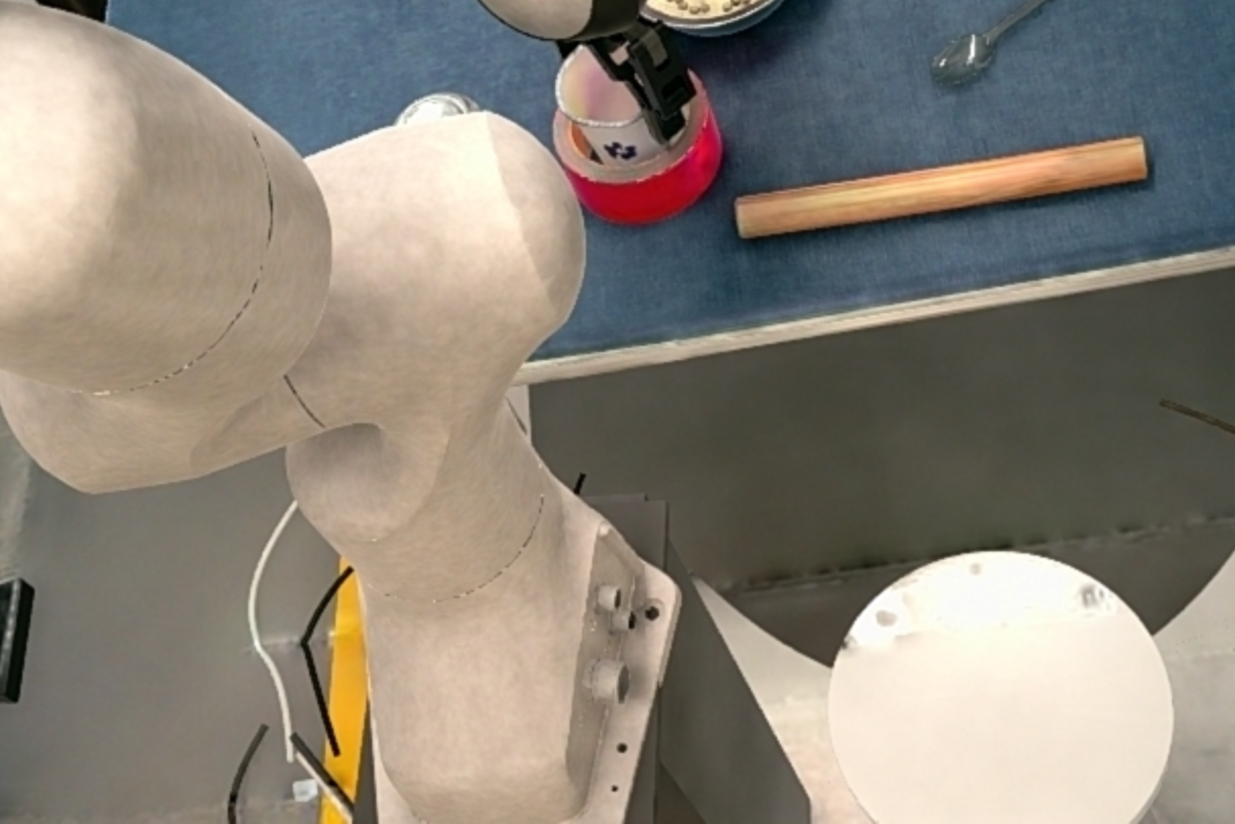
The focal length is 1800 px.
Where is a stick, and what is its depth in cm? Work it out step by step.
Location: (782, 212)
Edges: (736, 219), (1145, 157)
Size in the image = sqrt((1145 - 736)**2 + (219 - 157)**2) = 414 px
Physical size ~ 23.7 cm
Distance = focal length * physical size / size in the image = 1800 * 23.7 / 414 = 103.0 cm
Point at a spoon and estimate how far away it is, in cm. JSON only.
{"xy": [969, 57], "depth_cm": 113.0}
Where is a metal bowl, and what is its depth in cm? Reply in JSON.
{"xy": [743, 21], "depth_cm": 116.6}
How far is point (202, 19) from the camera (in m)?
1.353
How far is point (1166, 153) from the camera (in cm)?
105.8
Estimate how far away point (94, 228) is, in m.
0.473
